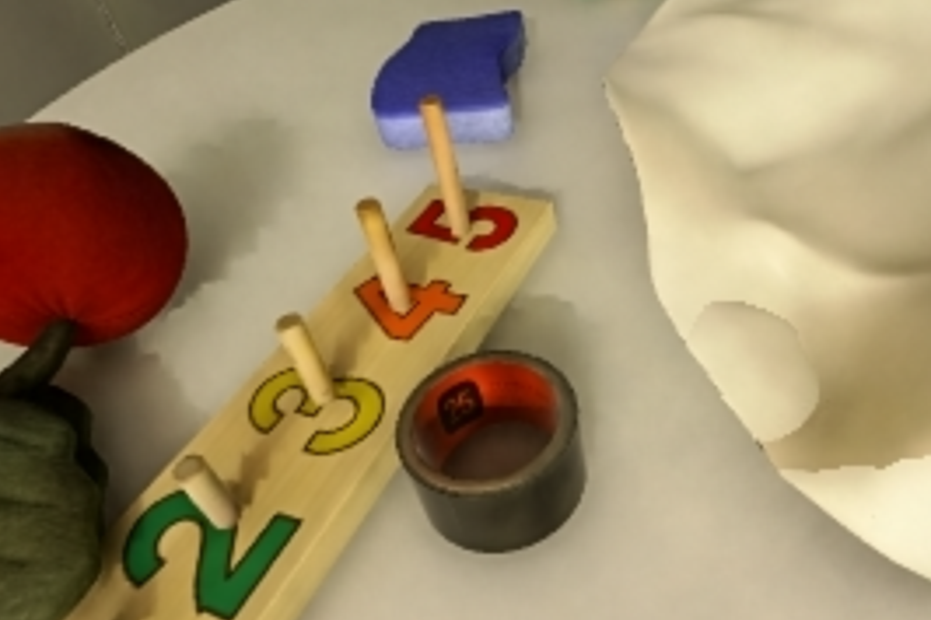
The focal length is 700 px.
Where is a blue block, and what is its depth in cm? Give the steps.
Position in the image: (484, 43)
Edges: (375, 86), (510, 75)
Apparent size = sqrt((510 - 375)**2 + (86 - 75)**2) = 135 px
Actual size ~ 6.8 cm
Distance = focal length * actual size / apparent size = 700 * 6.8 / 135 = 35.3 cm
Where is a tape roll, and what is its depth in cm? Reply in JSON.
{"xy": [505, 502], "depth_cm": 15.9}
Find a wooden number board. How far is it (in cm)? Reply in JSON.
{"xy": [267, 460], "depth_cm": 18.7}
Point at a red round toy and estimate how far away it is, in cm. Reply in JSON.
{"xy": [78, 211], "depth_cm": 21.2}
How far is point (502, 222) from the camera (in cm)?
25.5
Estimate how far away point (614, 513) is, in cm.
18.0
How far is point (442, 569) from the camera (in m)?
0.174
